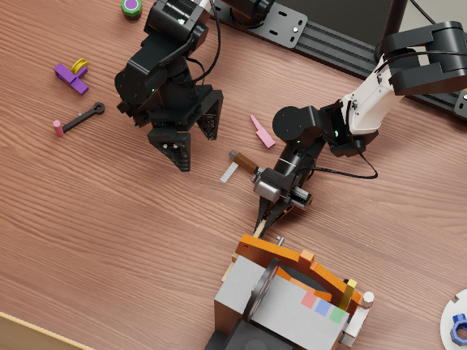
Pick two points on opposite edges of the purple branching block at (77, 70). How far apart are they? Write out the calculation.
Physical size ≈ 5.2 cm
Opposite edges: (66, 84), (86, 61)
Size in the image = sqrt((86 - 66)^2 + (84 - 61)^2) = 30 px
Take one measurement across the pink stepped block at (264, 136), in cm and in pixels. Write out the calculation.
Physical size ≈ 6.3 cm
Opposite edges: (251, 120), (272, 147)
Size in the image = sqrt((272 - 251)^2 + (147 - 120)^2) = 34 px
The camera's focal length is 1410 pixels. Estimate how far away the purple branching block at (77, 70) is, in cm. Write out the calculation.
Distance = focal length * physical size / size in the image = 1410 * 5.2 / 30 = 244.4 cm
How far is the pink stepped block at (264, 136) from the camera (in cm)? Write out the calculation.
Distance = focal length * physical size / size in the image = 1410 * 6.3 / 34 = 261.3 cm
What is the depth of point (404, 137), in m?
2.459
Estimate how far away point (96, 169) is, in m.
2.407
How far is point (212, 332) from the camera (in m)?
2.329
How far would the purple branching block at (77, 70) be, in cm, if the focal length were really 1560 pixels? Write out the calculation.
Distance = focal length * physical size / size in the image = 1560 * 5.2 / 30 = 270.4 cm
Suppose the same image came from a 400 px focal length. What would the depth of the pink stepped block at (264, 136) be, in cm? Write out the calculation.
Distance = focal length * physical size / size in the image = 400 * 6.3 / 34 = 74.1 cm
